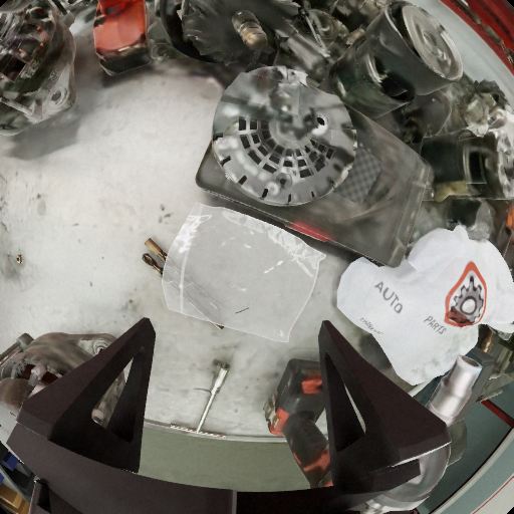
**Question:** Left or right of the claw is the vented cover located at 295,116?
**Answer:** Right

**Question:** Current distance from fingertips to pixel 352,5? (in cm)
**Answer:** Approximately 31.8 cm

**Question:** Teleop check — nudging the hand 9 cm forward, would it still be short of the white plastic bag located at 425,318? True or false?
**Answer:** False

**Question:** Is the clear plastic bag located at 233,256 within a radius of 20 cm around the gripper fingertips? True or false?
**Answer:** True

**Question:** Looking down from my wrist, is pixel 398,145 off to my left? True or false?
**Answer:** False

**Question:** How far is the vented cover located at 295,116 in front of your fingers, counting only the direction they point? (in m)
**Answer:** Approximately 0.104 m

